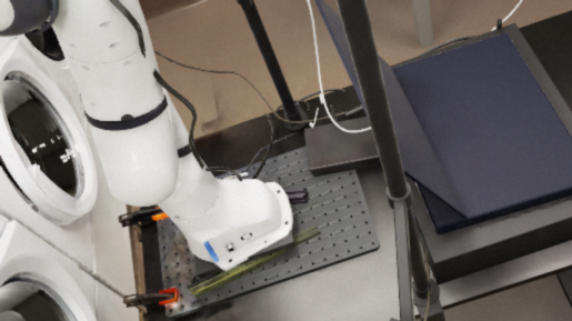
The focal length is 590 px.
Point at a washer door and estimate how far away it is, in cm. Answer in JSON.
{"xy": [44, 113], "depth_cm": 190.6}
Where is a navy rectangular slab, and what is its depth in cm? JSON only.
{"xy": [495, 133], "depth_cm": 111.3}
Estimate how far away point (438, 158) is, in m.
1.111
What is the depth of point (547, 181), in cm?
104.4
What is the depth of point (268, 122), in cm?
139.9
